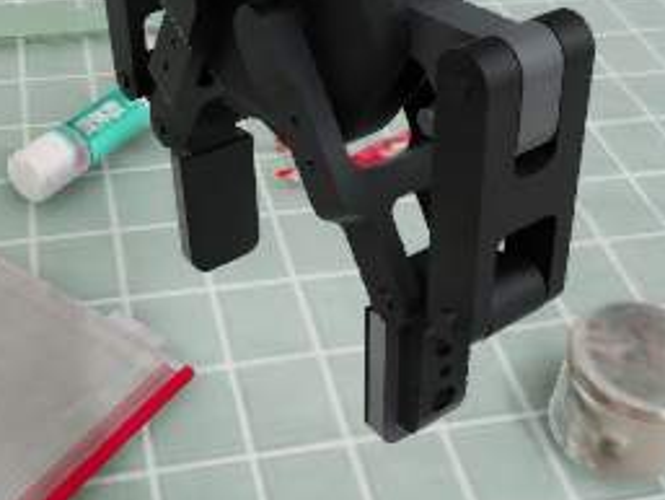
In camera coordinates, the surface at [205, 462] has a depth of 40 cm.
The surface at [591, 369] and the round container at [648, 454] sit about 4 cm from each other.
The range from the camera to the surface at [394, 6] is 18 cm.
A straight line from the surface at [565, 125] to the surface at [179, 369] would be 28 cm long.
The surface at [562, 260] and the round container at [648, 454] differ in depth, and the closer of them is the surface at [562, 260].
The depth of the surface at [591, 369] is 39 cm.
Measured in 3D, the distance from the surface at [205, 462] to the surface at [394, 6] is 26 cm.
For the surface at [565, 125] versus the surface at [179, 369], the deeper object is the surface at [179, 369].
